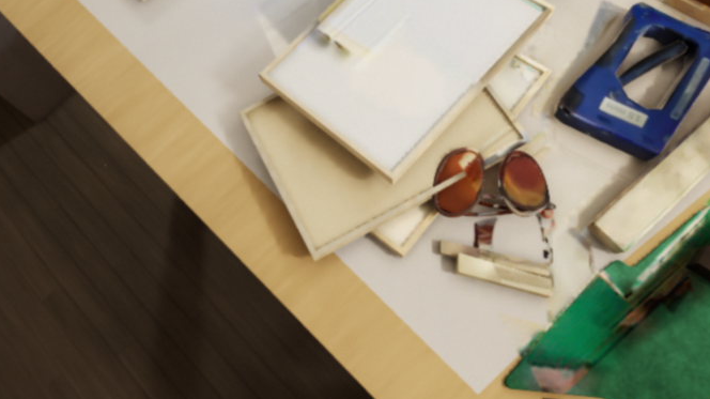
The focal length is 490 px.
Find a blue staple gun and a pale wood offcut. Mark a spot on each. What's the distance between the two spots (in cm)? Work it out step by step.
Blue staple gun: pixel (604, 121), depth ~ 57.6 cm
Pale wood offcut: pixel (681, 168), depth ~ 54.6 cm
Offset in the image plane ~ 8.8 cm
Depth offset = 57.6 - 54.6 = 3.0 cm
Total distance = sqrt(offset in the image plane**2 + depth offset**2) = sqrt(8.8**2 + 3.0**2) = 9.3 cm
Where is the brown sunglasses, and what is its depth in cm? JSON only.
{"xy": [515, 175], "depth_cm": 56.6}
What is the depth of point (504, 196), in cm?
55.7
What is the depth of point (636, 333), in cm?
52.5
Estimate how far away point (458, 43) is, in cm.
59.3
